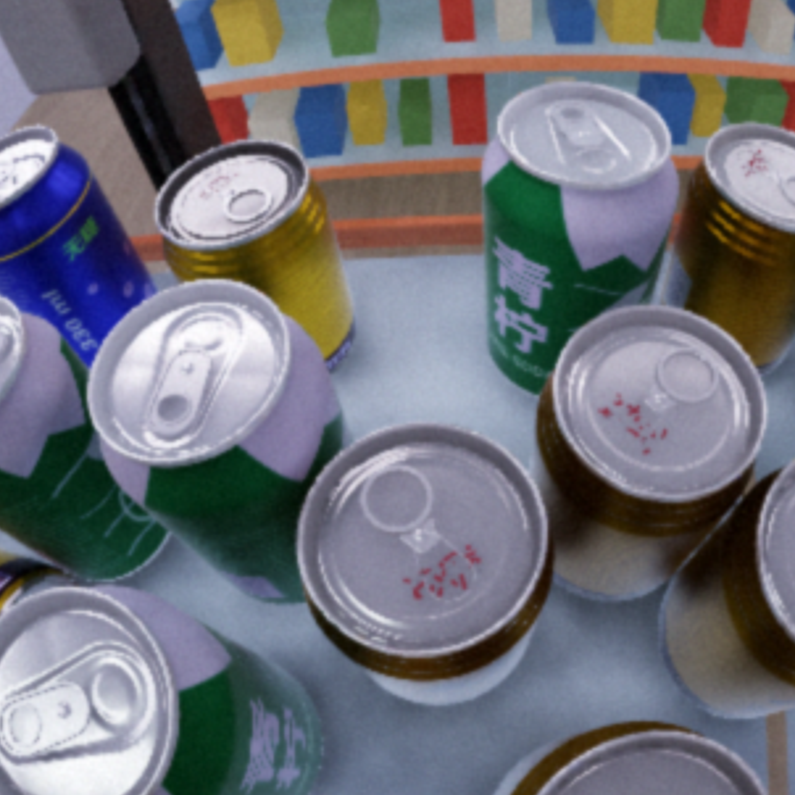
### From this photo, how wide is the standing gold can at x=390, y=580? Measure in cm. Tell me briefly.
I'd put it at 6.4 cm.

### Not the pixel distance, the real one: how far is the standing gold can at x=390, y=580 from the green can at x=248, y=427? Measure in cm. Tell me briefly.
Around 4.8 cm, point to point.

